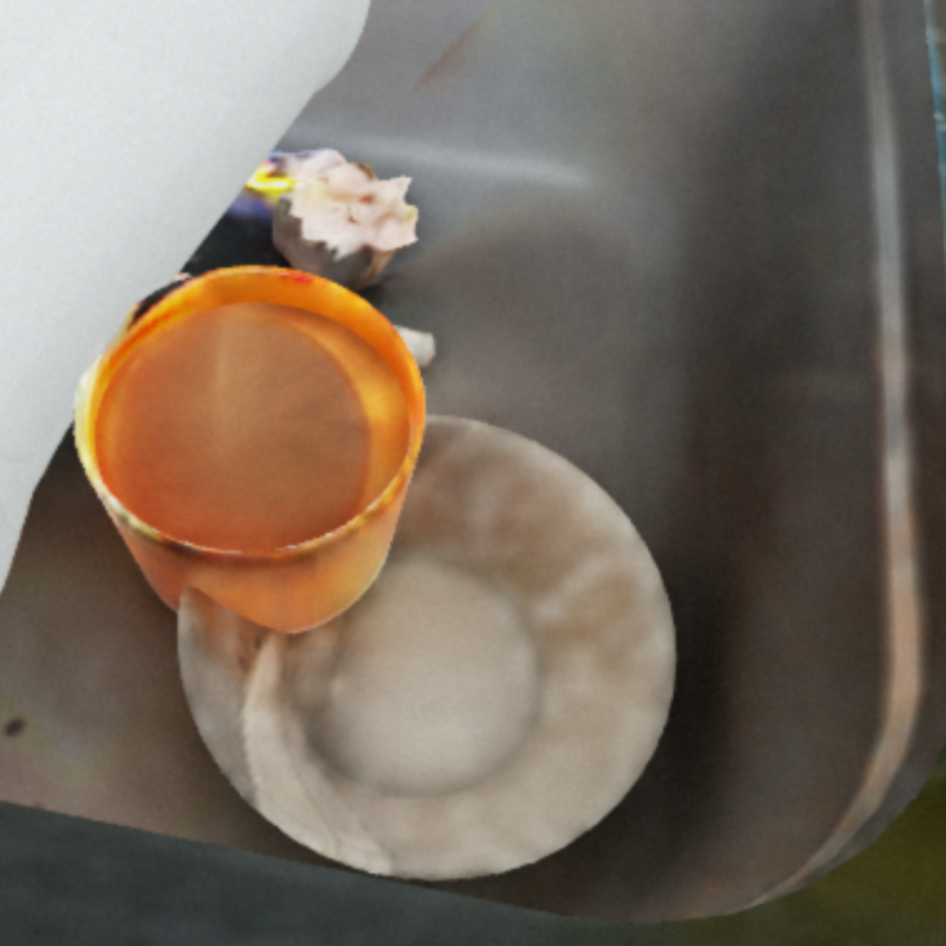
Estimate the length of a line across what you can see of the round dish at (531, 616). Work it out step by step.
Actual size: about 12.9 cm
Opposite edges: (248, 802), (637, 533)
Size in the image = sqrt((637 - 248)^2 + (802 - 533)^2) = 473 px
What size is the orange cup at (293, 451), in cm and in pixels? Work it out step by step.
Actual size: about 9.1 cm
Opposite edges: (73, 411), (412, 473)
Size in the image = sqrt((412 - 73)^2 + (473 - 411)^2) = 345 px
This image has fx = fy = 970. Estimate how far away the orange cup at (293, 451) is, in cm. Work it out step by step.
Distance from the camera = focal length * actual size / size in the image = 970 * 9.1 / 345 = 25.6 cm
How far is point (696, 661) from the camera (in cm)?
26.9
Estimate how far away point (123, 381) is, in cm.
27.3
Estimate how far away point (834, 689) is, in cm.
18.9
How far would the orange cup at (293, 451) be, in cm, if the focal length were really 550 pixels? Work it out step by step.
Distance from the camera = focal length * actual size / size in the image = 550 * 9.1 / 345 = 14.5 cm
